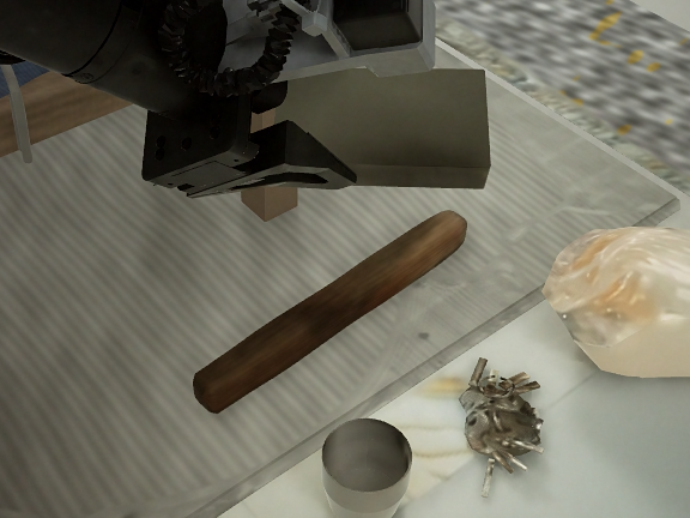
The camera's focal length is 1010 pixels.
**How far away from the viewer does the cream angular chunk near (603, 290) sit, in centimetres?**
approx. 81.4 centimetres

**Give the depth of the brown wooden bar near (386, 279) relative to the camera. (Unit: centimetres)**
approx. 86.9 centimetres

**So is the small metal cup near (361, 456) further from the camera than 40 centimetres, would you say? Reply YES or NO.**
YES

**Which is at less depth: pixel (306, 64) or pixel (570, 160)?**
pixel (306, 64)

